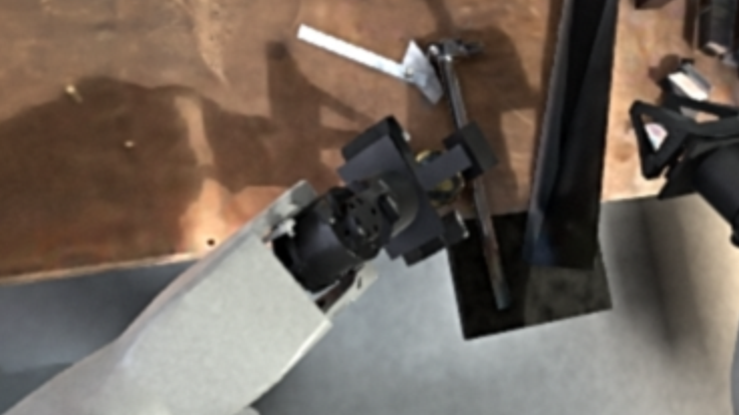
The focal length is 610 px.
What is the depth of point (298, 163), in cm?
62.6
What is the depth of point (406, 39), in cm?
68.4
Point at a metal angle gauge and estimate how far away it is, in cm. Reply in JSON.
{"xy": [412, 71], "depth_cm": 66.4}
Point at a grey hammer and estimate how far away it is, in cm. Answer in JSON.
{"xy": [450, 47], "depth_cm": 67.6}
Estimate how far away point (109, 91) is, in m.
0.57
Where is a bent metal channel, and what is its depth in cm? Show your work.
Location: (563, 197)
Endpoints: (552, 71), (612, 78)
Size in the image = √((612 − 552)² + (78 − 71)²) = 60 px
Real size ≈ 6.9 cm
Depth = focal length × real size ÷ size in the image = 610 × 6.9 ÷ 60 = 70.2 cm
